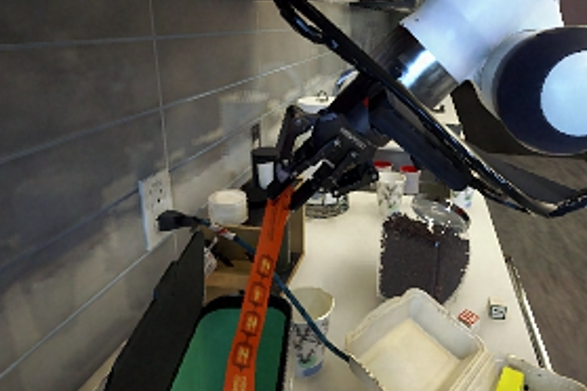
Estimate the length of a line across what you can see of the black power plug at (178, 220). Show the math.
Actual span: about 6.7 cm
Edge pixels: (158, 219), (201, 223)
Apparent span = sqrt((201 - 158)^2 + (223 - 219)^2) = 43 px
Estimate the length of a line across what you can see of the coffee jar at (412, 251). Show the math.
Actual span: about 19.3 cm
Edge pixels: (378, 249), (470, 255)
Apparent span = sqrt((470 - 378)^2 + (255 - 249)^2) = 92 px
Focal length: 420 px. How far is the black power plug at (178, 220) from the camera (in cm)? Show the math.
Depth = focal length * actual span / apparent span = 420 * 6.7 / 43 = 65.4 cm
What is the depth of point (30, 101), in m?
0.43
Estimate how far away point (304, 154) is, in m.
0.45
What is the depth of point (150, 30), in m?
0.61
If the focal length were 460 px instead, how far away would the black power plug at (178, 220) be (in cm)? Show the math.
Depth = focal length * actual span / apparent span = 460 * 6.7 / 43 = 71.7 cm
